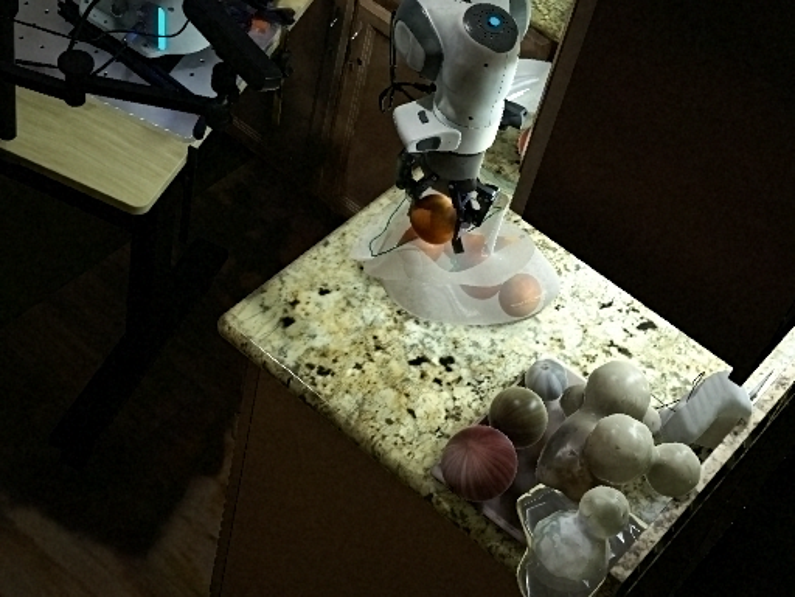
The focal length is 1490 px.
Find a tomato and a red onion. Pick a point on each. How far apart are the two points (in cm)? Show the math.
Tomato: at (441, 215), depth ≈ 198.2 cm
Red onion: at (477, 453), depth ≈ 185.7 cm
Difference in the image plane ≈ 30.7 cm
Depth difference = 198.2 - 185.7 = 12.5 cm
Distance = √(difference in the image plane² + depth difference²) = √(30.7² + 12.5²) = 33.1 cm
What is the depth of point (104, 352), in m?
3.100
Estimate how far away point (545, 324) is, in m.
2.142
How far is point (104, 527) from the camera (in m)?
2.836
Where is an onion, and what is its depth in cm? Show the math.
Pixel: (506, 406)
Edges: (495, 394), (541, 435)
Span in pixels = √((541 - 495)² + (435 - 394)²) = 62 px
Real span ≈ 8.0 cm
Distance from the camera = focal length × real span / span in pixels = 1490 × 8.0 / 62 = 192.3 cm
